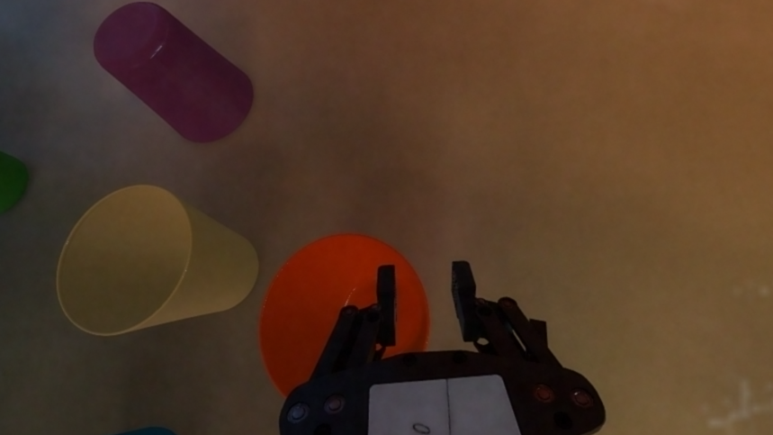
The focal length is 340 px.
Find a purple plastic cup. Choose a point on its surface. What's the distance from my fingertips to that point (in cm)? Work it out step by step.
Where the fingertips would meet: at (424, 282), depth ≈ 16.1 cm
Purple plastic cup: at (160, 50), depth ≈ 22.6 cm
Forward = object depth - fingertip depth = 22.6 - 16.1 = 6.5 cm
Right of the fingertips ≈ -17.0 cm
Down from the fingertips ≈ -13.7 cm
Total distance = sqrt(forward^2 + right^2 + down^2) = sqrt(6.5^2 + (-17.0)^2 + (-13.7)^2) = 22.8 cm
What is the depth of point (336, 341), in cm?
12.3
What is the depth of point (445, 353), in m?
0.112
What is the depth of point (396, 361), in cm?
11.0
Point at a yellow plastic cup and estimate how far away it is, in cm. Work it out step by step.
Pixel: (193, 258)
Opposite edges: (137, 184), (168, 322)
Span in the image = sqrt((168 - 137)^2 + (322 - 184)^2) = 141 px
Physical span ≈ 8.0 cm
Depth = focal length * physical span / span in the image = 340 * 8.0 / 141 = 19.3 cm
